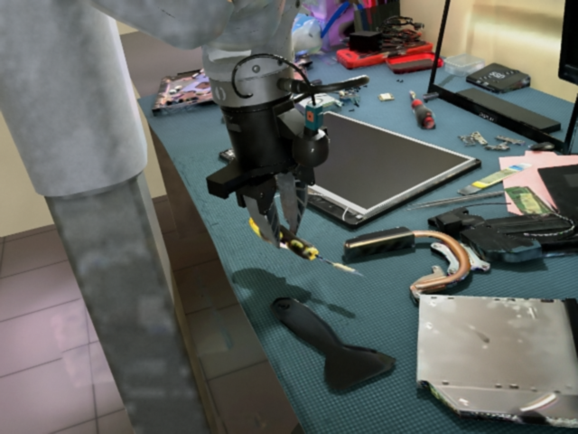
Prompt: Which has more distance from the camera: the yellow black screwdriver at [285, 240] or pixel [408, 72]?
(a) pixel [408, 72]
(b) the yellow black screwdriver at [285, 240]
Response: a

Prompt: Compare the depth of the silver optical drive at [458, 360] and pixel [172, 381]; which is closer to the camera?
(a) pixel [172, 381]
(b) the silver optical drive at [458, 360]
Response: b

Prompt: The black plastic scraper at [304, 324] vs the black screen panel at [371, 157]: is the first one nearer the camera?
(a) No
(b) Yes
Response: b

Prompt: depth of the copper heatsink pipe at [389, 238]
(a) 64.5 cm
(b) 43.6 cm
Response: a

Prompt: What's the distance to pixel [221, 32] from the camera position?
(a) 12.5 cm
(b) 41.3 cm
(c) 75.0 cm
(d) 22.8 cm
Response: d

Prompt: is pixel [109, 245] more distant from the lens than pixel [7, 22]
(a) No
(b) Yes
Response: b

